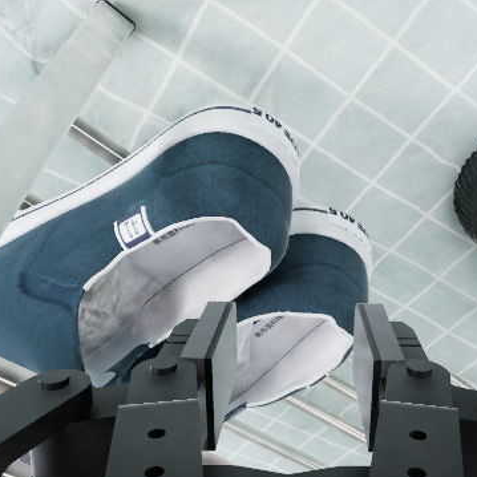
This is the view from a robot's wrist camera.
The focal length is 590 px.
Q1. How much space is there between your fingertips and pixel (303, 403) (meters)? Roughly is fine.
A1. about 0.30 meters

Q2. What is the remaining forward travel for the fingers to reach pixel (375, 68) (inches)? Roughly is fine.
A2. about 9 inches

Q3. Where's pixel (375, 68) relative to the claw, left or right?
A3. right

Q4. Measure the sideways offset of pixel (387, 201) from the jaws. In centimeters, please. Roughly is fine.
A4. 6 centimeters right

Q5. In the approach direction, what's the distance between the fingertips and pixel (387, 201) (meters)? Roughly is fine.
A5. about 0.26 meters

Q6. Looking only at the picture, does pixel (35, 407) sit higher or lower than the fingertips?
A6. lower

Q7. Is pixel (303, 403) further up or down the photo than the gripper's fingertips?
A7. down

